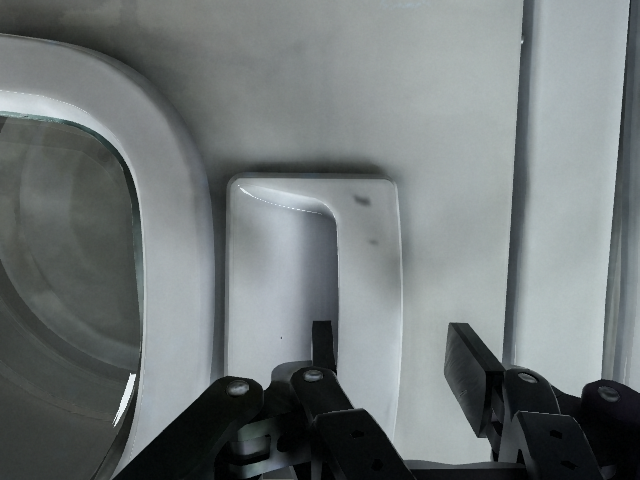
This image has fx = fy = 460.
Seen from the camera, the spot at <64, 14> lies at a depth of 7 inches.
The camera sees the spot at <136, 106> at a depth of 6 inches.
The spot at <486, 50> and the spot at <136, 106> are 5 inches apart.
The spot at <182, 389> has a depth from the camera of 7 inches.
